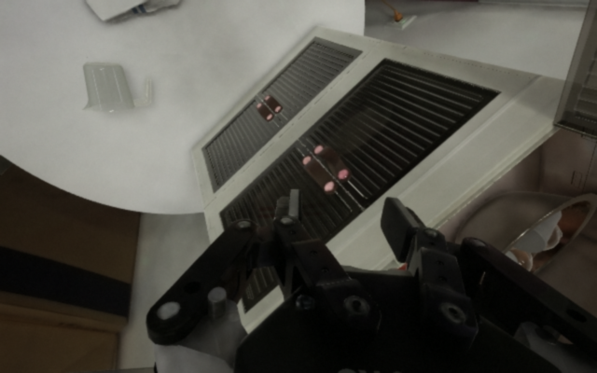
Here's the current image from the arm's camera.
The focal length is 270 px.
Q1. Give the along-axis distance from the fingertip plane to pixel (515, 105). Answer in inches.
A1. about 5.1 inches

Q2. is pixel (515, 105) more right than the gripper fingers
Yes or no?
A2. yes

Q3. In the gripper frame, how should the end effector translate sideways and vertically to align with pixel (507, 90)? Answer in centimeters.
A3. right: 20.0 centimeters, then up: 6.2 centimeters

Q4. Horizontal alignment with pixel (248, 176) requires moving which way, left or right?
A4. left

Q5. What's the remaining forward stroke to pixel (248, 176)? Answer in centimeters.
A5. about 30.8 centimeters

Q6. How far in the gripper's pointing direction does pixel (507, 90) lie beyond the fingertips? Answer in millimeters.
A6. about 149 millimeters

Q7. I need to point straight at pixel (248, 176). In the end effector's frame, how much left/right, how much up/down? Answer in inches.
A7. left: 4.5 inches, then down: 3.7 inches

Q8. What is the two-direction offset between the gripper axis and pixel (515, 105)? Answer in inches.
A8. right: 7.7 inches, then up: 1.9 inches

